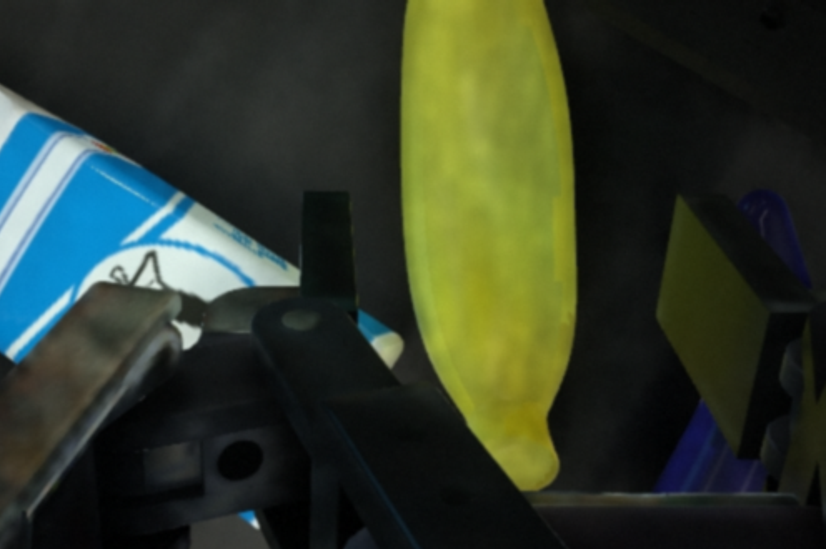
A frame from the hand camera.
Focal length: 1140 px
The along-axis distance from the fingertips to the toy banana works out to 1.3 cm.
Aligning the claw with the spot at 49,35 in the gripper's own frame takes 8.6 cm to the left and 0.9 cm up.
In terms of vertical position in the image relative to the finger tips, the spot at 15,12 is further up.
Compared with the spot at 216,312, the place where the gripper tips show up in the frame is higher.
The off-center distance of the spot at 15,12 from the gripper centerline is 9.3 cm to the left.
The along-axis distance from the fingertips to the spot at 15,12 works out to 8.8 cm.
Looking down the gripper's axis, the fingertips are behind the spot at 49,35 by 8.5 cm.
